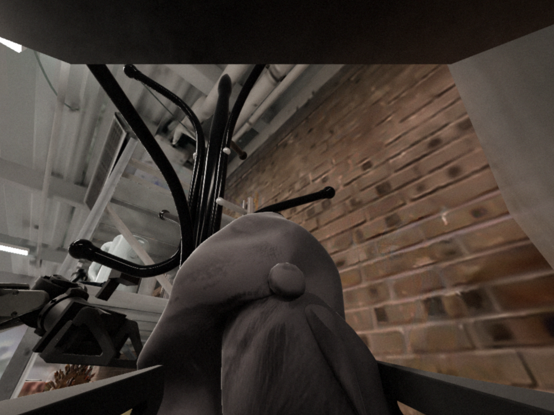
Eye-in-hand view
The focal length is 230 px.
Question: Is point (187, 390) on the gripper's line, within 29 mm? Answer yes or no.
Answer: no

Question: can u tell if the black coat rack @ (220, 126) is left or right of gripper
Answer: The black coat rack @ (220, 126)? left.

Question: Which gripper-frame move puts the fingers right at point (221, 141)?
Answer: Move the gripper 67 mm left, 214 mm up and 245 mm forward.

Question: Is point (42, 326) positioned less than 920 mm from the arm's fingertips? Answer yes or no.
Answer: yes

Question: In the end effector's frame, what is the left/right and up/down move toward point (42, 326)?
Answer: The in-plane displacement from the gripper axis to point (42, 326) amounts to 330 mm left and 73 mm down.

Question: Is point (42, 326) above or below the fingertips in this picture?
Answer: In the picture, point (42, 326) is above the fingertips.

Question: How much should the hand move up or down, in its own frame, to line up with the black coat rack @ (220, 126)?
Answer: The black coat rack @ (220, 126) is 245 mm up.

